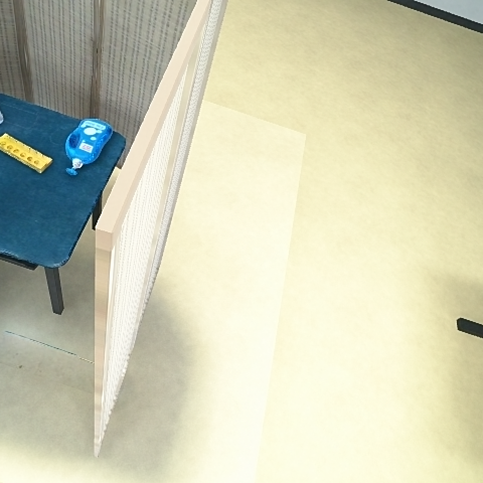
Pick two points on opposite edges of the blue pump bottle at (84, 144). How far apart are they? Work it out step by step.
Real size ~ 14.6 cm
Edges: (71, 133), (97, 156)
Size in pixels = sqrt((97 - 71)**2 + (156 - 133)**2) = 35 px
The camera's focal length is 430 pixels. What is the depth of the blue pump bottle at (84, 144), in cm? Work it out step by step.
Distance = focal length * real size / size in pixels = 430 * 14.6 / 35 = 179.4 cm
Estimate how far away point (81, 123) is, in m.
1.78
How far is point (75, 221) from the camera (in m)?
1.59
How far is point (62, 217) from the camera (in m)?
1.59
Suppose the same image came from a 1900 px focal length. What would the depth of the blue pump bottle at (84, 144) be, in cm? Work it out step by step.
Distance = focal length * real size / size in pixels = 1900 * 14.6 / 35 = 792.6 cm
